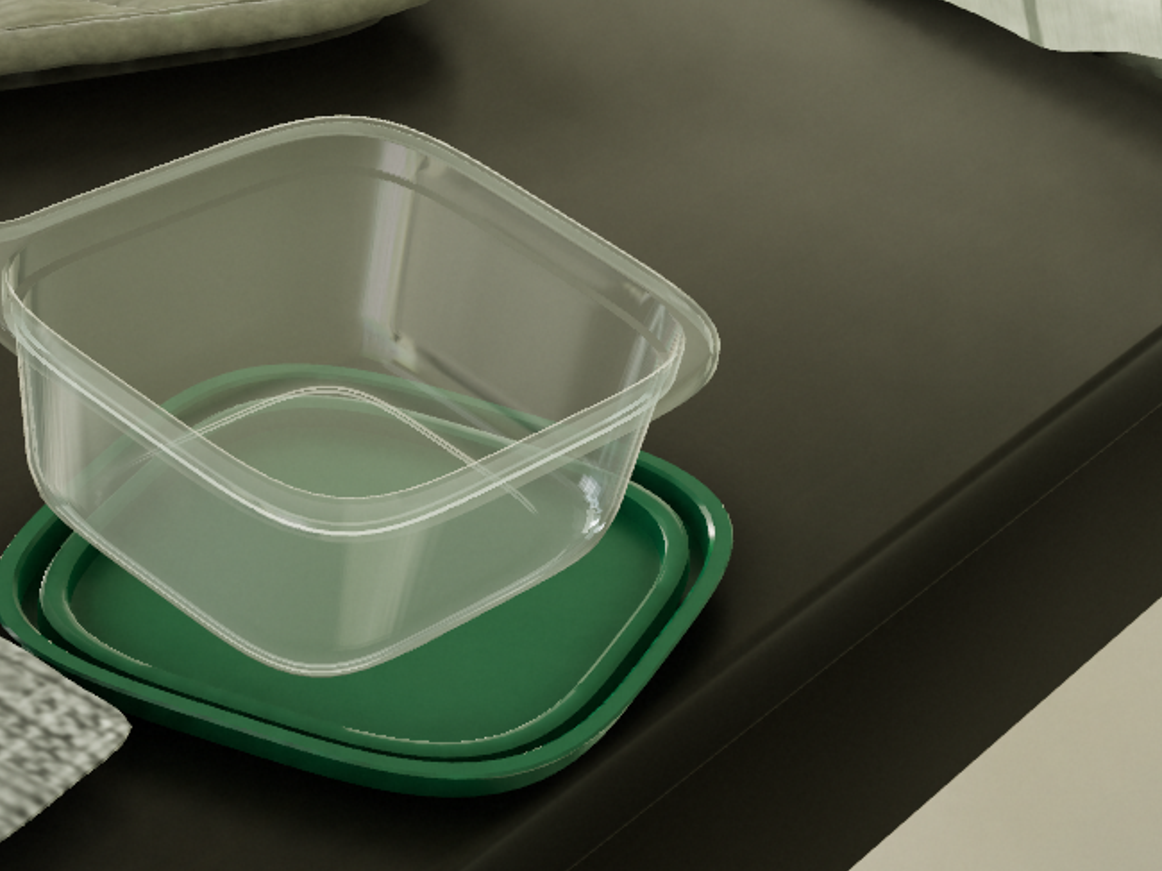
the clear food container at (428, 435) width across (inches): 3.6
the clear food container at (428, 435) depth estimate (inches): 21.6
